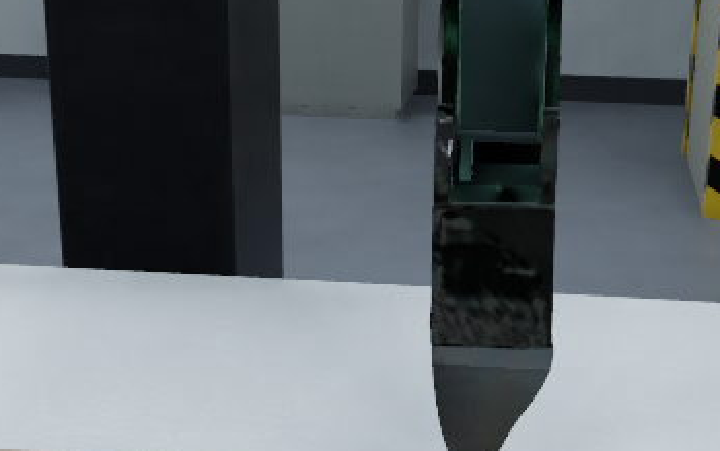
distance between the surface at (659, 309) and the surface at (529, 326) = 10.4 inches
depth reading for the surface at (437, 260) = 10.8 inches
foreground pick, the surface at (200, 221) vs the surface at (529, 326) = the surface at (529, 326)
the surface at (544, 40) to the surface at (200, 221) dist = 29.7 inches
